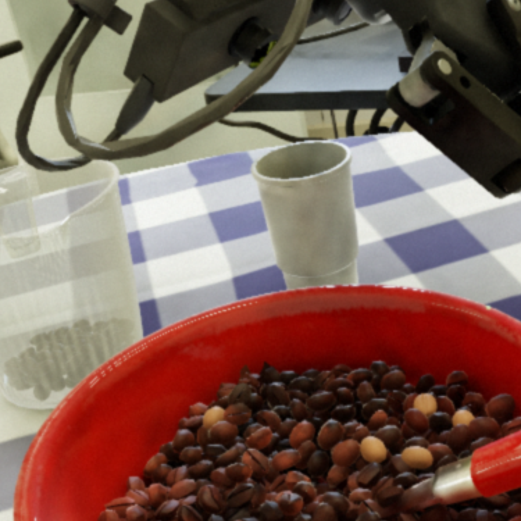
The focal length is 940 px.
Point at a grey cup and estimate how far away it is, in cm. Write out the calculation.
Position in the image: (304, 239)
Edges: (265, 218), (355, 210)
Size in the image = √((355 − 265)² + (218 − 210)²) = 90 px
True size ≈ 4.0 cm
Distance = focal length × true size ÷ size in the image = 940 × 4.0 ÷ 90 = 41.8 cm
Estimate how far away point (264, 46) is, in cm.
39.8
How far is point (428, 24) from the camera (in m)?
0.34
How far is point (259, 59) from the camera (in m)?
0.40
